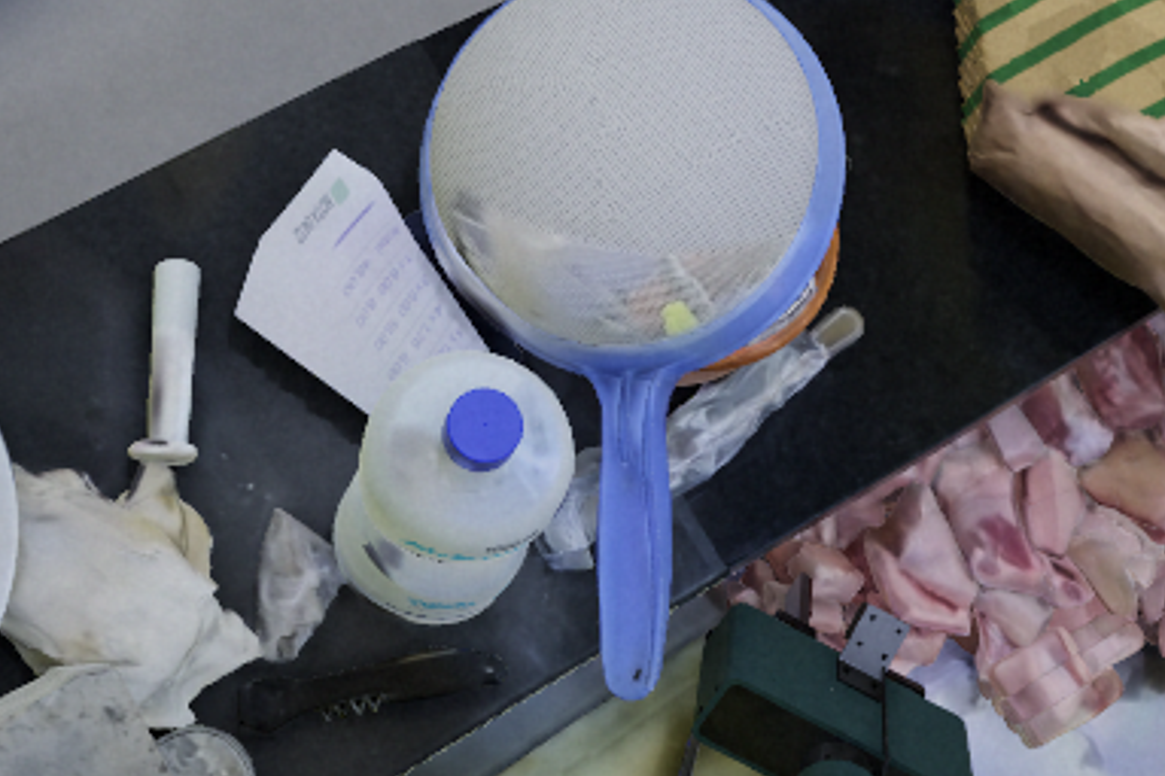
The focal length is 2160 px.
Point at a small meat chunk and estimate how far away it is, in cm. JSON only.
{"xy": [844, 576], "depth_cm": 129.0}
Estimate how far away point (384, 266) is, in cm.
110.2
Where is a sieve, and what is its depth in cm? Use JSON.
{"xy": [619, 89], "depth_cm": 101.9}
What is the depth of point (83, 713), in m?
0.954
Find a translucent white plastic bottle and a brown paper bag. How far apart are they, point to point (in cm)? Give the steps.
Translucent white plastic bottle: at (451, 549), depth ≈ 90.5 cm
Brown paper bag: at (1130, 86), depth ≈ 118.4 cm
Difference across the image ≈ 40.7 cm
Depth difference = 118.4 - 90.5 = 27.9 cm
Distance = √(difference across the image² + depth difference²) = √(40.7² + 27.9²) = 49.3 cm
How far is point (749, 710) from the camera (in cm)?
111.4
